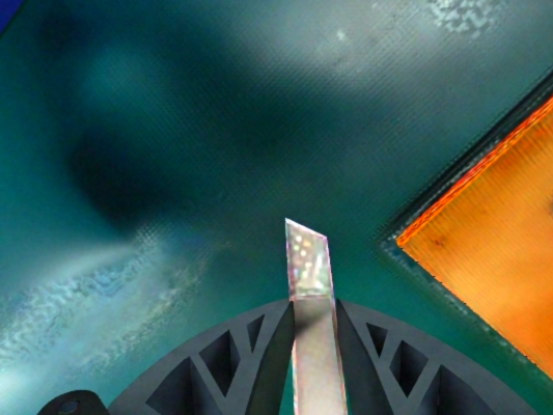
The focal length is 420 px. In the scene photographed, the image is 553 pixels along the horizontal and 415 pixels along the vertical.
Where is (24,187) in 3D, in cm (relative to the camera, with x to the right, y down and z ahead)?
(-12.5, -1.0, 21.4)

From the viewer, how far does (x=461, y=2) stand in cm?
16.9

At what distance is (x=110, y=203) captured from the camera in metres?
0.21

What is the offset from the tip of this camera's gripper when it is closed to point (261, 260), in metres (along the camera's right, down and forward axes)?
(-0.019, -0.008, 0.100)

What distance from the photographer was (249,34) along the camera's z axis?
180 mm

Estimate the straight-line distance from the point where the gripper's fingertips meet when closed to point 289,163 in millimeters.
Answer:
98

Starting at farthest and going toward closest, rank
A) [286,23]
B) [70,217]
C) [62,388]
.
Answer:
[62,388] > [70,217] > [286,23]

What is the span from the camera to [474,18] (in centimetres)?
17.0

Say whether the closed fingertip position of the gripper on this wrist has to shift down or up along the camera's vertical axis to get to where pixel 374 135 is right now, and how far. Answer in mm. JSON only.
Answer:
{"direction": "up", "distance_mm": 69}

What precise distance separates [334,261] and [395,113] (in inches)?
3.14

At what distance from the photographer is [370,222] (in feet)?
0.68

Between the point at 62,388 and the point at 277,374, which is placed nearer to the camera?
the point at 277,374

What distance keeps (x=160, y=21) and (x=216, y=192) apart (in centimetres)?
7.9

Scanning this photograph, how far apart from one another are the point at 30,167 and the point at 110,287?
0.07m

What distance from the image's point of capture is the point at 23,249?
0.745 feet

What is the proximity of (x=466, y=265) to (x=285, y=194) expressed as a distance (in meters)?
0.09

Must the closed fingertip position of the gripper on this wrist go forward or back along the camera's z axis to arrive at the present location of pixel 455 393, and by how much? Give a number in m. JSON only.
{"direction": "back", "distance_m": 0.047}

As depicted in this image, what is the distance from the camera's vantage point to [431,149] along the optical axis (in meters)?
0.19

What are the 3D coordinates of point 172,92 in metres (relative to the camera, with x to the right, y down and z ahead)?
(-0.047, -0.052, 0.191)

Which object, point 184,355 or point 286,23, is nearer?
point 184,355

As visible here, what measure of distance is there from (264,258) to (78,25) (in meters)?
0.14

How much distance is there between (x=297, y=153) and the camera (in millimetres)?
197

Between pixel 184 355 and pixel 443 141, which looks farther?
pixel 443 141

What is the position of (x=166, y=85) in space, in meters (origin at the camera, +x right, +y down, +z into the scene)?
(-0.049, -0.055, 0.190)

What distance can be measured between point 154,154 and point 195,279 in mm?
70

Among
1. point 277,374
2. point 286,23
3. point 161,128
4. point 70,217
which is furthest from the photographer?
point 70,217

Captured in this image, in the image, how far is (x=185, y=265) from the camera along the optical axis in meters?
0.22
